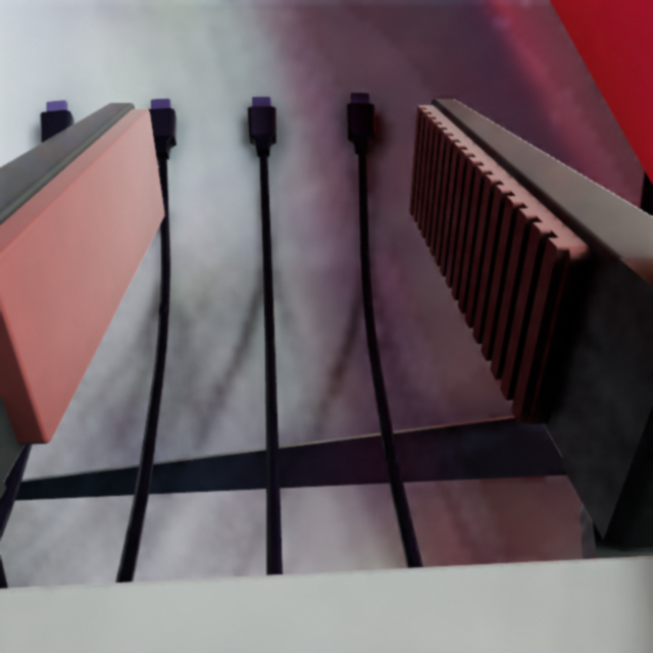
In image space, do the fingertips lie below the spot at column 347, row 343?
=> no
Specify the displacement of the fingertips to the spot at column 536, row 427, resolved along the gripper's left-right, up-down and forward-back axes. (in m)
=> 0.071 metres to the right; 0.083 metres down; 0.012 metres forward
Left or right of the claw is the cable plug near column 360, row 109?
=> right
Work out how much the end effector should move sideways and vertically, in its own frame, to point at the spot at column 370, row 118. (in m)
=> 0.029 metres to the right; 0.011 metres down
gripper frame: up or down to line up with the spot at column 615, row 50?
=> up
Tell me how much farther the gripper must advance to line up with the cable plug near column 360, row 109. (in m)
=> around 0.096 metres
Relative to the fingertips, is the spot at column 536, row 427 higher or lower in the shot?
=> lower
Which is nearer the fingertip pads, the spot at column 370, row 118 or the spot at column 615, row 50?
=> the spot at column 370, row 118
